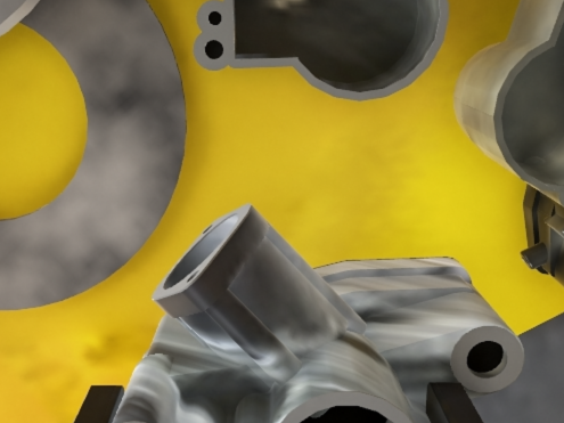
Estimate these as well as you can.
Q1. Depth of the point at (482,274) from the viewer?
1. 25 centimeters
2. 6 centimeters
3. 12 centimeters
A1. 1. 25 centimeters

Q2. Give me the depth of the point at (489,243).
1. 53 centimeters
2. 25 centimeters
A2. 2. 25 centimeters

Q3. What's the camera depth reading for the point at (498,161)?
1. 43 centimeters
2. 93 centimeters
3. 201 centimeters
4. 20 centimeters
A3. 4. 20 centimeters

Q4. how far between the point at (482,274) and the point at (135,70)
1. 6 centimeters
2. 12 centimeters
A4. 2. 12 centimeters

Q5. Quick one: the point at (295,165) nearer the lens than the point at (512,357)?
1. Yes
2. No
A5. 2. No

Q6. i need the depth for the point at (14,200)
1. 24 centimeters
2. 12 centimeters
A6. 1. 24 centimeters

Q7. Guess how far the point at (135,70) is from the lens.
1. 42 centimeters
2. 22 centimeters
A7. 2. 22 centimeters

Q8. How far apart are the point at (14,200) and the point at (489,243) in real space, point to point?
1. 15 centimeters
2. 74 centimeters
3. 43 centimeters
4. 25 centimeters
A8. 1. 15 centimeters

